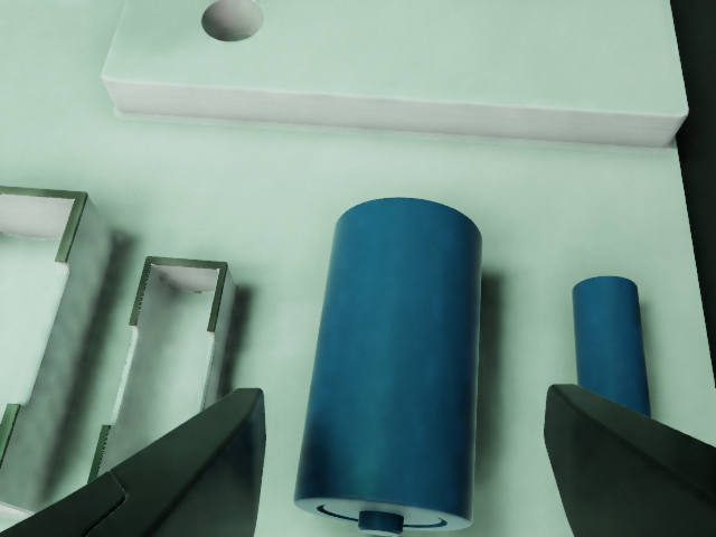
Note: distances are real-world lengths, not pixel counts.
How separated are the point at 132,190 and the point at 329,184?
51mm

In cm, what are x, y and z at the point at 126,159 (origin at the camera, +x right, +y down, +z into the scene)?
(-6.1, -2.9, 17.9)

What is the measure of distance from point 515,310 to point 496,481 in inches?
1.56

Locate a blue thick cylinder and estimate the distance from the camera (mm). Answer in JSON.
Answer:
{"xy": [426, 273], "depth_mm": 127}

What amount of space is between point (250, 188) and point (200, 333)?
0.04 m

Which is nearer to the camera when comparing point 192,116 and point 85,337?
point 85,337

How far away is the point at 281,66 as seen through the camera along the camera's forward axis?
0.576 ft

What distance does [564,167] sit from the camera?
6.99 inches

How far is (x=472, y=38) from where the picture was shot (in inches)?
7.08

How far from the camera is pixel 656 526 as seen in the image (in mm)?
76

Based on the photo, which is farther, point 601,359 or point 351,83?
point 351,83

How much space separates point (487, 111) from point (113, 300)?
0.10 metres

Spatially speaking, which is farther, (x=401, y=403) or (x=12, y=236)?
(x=12, y=236)

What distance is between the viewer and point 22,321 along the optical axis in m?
0.16

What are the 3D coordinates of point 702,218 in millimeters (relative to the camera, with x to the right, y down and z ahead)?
(90, -13, 178)

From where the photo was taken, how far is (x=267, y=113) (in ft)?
0.59

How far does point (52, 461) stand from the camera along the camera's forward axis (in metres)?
0.14

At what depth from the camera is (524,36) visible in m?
0.18
